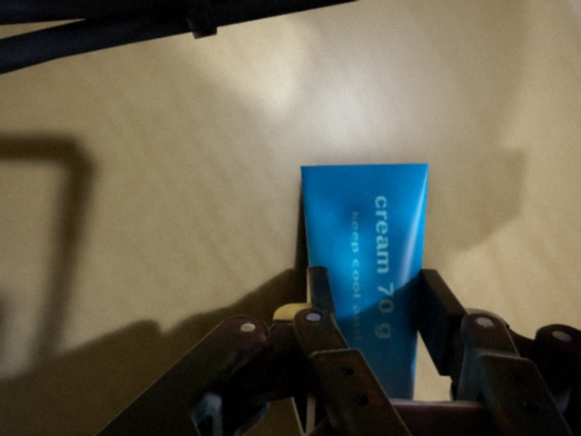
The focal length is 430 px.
estimated depth of the surface at (555, 25): 21.6cm
closest between the surface at (60, 70) and the surface at (240, 385): the surface at (240, 385)
sensor-to-surface at (80, 302) distance: 14.6cm
